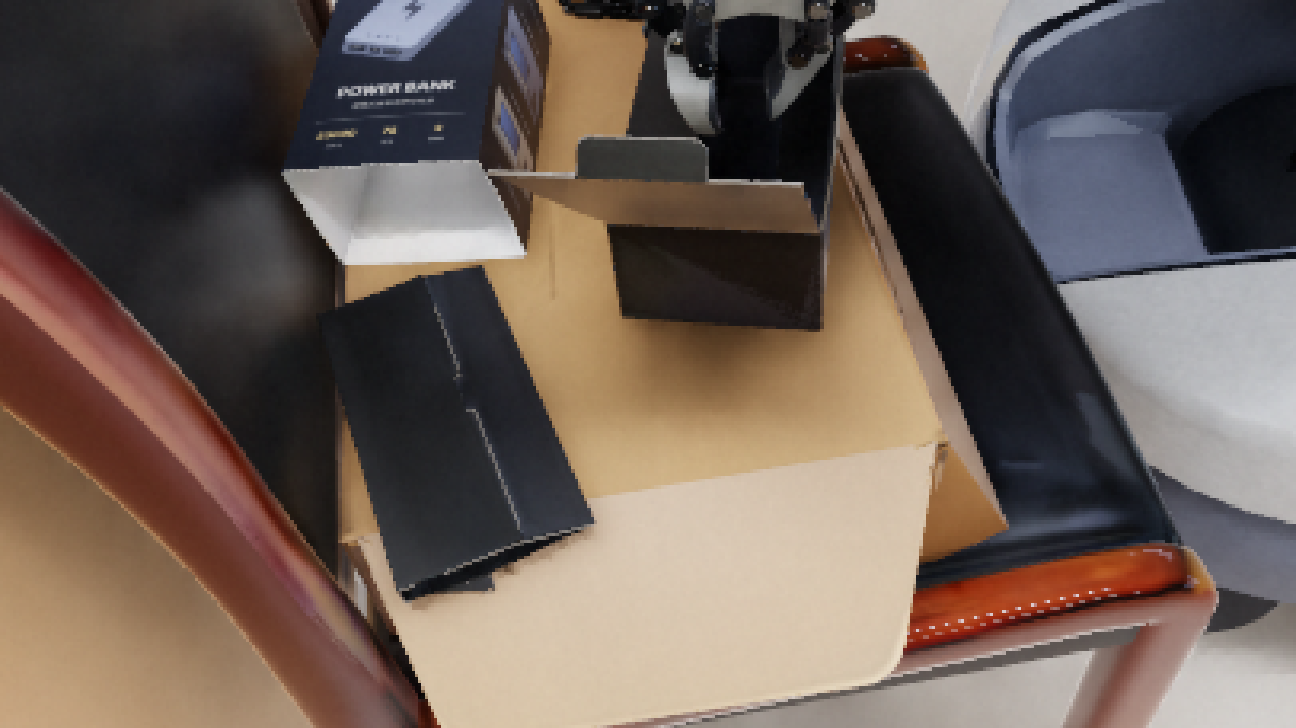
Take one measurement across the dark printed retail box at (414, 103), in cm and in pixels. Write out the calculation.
Real size ~ 13.2 cm
Edge pixels: (306, 91), (542, 118)
Size in pixels = sqrt((542 - 306)**2 + (118 - 91)**2) = 238 px
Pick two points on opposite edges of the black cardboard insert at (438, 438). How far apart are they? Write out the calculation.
Real size ~ 8.8 cm
Edge pixels: (361, 469), (542, 399)
Size in pixels = sqrt((542 - 361)**2 + (469 - 399)**2) = 194 px
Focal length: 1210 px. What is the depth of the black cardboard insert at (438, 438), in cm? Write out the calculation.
Distance = focal length * real size / size in pixels = 1210 * 8.8 / 194 = 54.9 cm
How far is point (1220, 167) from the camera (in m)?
1.00
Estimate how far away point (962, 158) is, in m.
0.77
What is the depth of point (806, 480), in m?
0.52
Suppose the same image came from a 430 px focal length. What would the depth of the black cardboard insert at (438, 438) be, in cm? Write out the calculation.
Distance = focal length * real size / size in pixels = 430 * 8.8 / 194 = 19.5 cm
